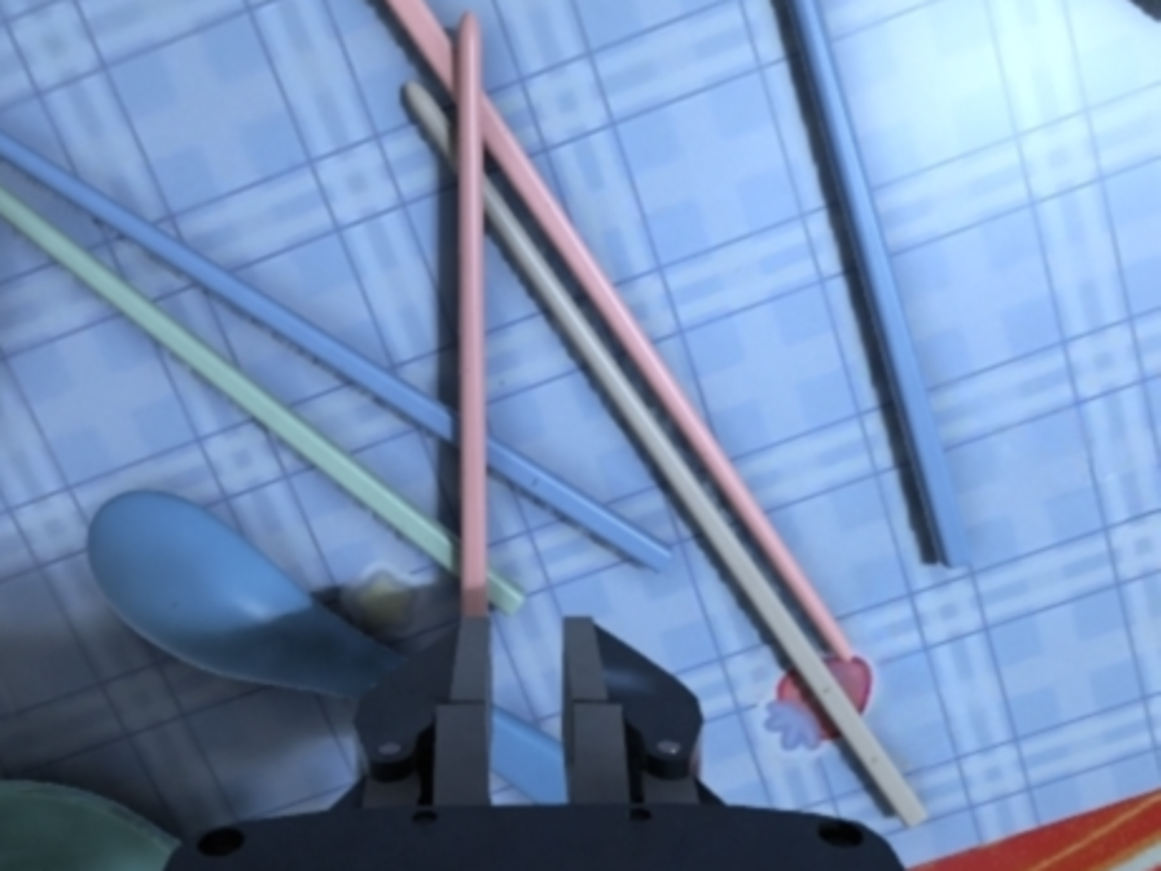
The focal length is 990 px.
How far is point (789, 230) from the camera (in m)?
0.23
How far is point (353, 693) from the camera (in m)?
0.25
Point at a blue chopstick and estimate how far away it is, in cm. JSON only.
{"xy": [210, 270], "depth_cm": 23.0}
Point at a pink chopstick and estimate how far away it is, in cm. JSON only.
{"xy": [477, 487], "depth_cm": 23.5}
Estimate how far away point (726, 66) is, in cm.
22.6
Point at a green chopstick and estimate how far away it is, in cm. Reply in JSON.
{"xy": [280, 421], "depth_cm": 23.8}
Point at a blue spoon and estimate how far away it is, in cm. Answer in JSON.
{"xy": [248, 633], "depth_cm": 23.6}
